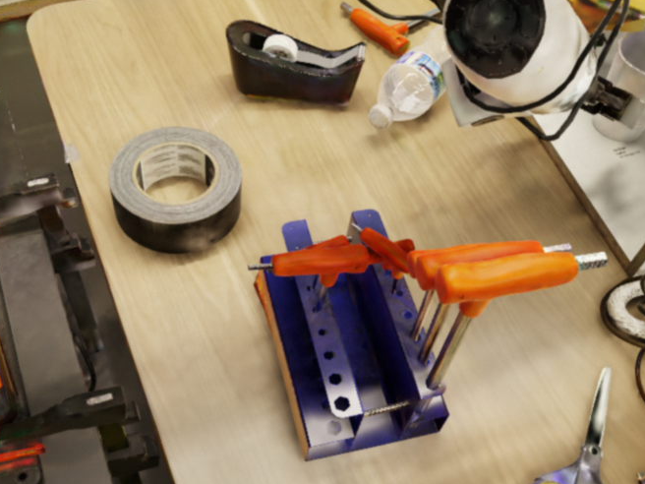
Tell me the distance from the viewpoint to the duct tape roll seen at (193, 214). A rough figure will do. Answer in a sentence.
Measured from the camera, the duct tape roll seen at (193, 214) is 0.69 meters away.
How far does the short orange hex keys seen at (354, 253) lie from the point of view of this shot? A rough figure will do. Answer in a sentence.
From the lens, the short orange hex keys seen at (354, 253) are about 0.55 meters away.
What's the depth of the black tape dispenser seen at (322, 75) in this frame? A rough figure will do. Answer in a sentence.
The black tape dispenser seen at (322, 75) is at a depth of 0.83 meters.
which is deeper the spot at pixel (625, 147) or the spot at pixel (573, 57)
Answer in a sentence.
Between the spot at pixel (625, 147) and the spot at pixel (573, 57), the greater distance from the camera belongs to the spot at pixel (625, 147).
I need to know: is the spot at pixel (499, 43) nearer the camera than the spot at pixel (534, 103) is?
Yep.
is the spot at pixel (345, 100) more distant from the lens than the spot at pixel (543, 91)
Yep.
